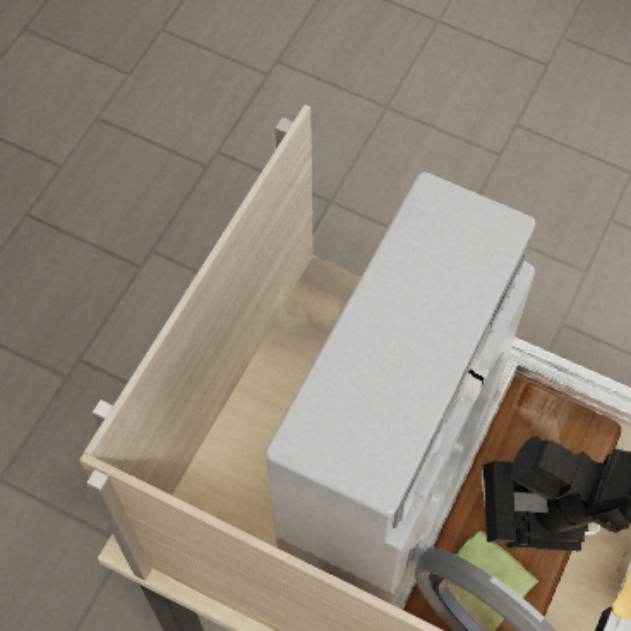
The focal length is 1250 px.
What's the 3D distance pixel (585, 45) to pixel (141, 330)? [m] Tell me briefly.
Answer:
About 1.34 metres, straight-line.
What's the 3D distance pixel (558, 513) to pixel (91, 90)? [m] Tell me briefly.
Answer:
About 2.00 metres, straight-line.
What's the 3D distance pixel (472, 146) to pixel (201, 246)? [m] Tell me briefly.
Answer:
About 0.70 metres, straight-line.
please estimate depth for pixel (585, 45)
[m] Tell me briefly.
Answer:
Roughly 3.14 metres from the viewpoint.
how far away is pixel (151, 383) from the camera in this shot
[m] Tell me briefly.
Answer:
1.55 metres.
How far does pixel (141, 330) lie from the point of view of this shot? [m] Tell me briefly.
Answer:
Pixel (141, 330) sits about 2.80 metres away.
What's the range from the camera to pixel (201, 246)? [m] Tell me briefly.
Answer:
Somewhere near 2.89 metres.
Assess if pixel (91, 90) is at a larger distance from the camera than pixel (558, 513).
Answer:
yes
